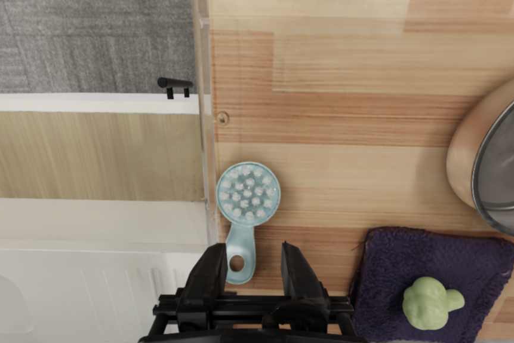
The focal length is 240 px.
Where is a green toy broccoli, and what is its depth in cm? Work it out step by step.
Location: (430, 311)
Edge pixels: (410, 323), (444, 287)
Apparent size = sqrt((444 - 410)^2 + (323 - 287)^2) = 50 px
Real size ≈ 3.5 cm
Distance = focal length * real size / apparent size = 240 * 3.5 / 50 = 16.8 cm
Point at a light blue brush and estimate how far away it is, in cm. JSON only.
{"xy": [245, 205], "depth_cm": 14.2}
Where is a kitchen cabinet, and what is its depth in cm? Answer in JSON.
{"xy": [80, 105], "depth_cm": 26.5}
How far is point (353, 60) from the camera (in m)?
0.139
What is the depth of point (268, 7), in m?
0.130
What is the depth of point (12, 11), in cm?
64.3
